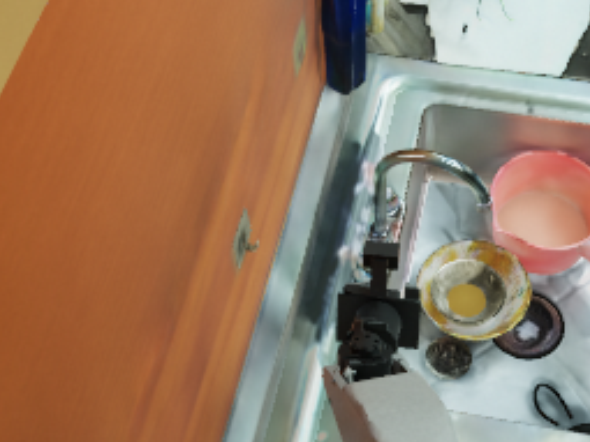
depth of the spot at [100, 63]: 2.3 ft
the steel tap @ [392, 227] depth: 4.8 ft
line length the pink plastic container @ [537, 197] to the small bowl @ [468, 295]: 0.7 ft
the small bowl @ [468, 295] camera distance: 5.3 ft
